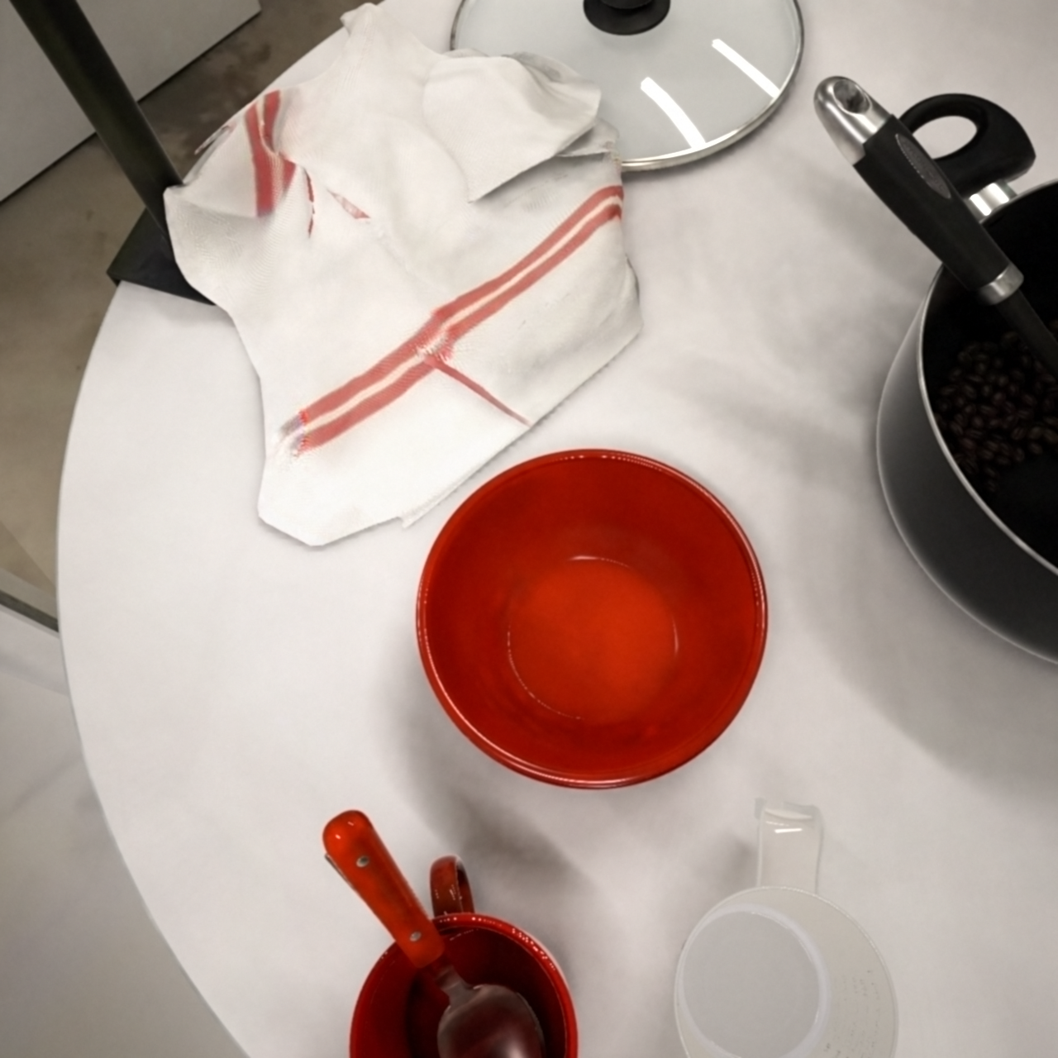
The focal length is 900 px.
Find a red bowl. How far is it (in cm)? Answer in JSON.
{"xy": [606, 582], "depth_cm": 47.7}
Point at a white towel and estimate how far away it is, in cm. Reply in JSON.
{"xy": [407, 174], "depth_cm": 55.5}
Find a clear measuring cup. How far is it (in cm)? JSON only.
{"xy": [831, 996], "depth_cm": 39.9}
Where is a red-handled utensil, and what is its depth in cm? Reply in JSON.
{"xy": [498, 1008], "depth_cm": 39.0}
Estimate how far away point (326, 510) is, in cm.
51.6
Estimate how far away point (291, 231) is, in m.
0.57
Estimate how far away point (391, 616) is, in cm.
49.3
